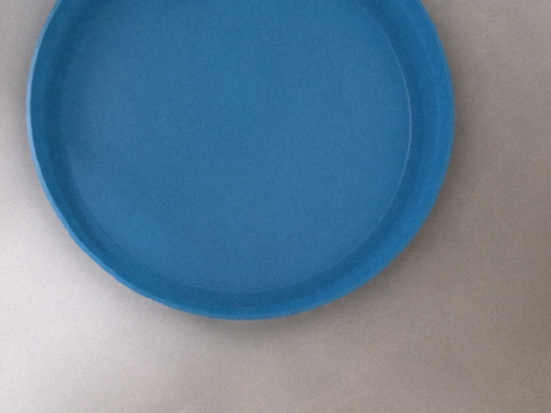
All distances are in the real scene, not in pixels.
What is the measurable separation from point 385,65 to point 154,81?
80 mm

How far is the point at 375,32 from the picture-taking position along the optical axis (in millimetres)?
177

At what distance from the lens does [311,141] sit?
0.558ft

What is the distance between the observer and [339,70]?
0.174 meters

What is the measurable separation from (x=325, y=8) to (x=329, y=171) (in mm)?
58

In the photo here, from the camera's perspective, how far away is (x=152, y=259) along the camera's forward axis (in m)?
0.158

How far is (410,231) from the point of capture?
157 millimetres

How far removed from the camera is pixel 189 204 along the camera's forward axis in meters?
0.161

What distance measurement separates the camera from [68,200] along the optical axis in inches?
6.08

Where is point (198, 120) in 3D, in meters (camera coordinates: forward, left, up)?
(0.164, 0.026, 0.029)

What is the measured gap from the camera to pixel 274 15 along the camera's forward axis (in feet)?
0.563

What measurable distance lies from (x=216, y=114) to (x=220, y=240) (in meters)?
0.042

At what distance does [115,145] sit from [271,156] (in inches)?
2.06

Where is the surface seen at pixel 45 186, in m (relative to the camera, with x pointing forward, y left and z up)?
(0.137, 0.068, 0.006)
